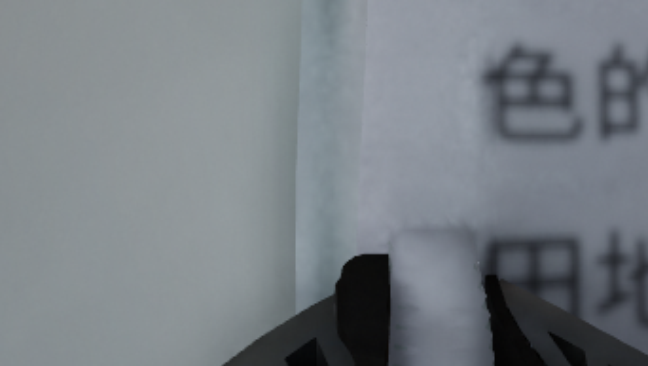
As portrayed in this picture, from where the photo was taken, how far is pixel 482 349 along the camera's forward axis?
9.2 centimetres

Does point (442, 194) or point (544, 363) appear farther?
point (442, 194)

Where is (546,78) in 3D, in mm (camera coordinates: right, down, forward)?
(24, -11, 114)

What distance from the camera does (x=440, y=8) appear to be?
0.378ft

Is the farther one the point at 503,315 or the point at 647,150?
the point at 647,150

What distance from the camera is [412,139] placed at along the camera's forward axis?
0.110m

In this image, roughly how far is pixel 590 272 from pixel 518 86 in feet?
0.069

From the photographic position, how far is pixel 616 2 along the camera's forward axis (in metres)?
0.116

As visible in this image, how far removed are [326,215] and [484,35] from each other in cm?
2.6

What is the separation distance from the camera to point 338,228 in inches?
4.29

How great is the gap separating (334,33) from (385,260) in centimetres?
2.9

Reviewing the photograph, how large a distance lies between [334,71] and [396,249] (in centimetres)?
2.4

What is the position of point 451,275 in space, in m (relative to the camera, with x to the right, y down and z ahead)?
(0.012, 0.008, 0.095)

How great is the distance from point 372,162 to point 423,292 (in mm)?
19

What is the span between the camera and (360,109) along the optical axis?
113mm

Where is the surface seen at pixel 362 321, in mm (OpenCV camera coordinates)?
(3, 12, 88)

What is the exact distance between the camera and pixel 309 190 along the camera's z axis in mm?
111

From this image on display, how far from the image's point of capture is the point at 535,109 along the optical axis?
0.112 metres

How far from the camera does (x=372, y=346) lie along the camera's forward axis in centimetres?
8.4

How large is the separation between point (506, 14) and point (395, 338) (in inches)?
1.61
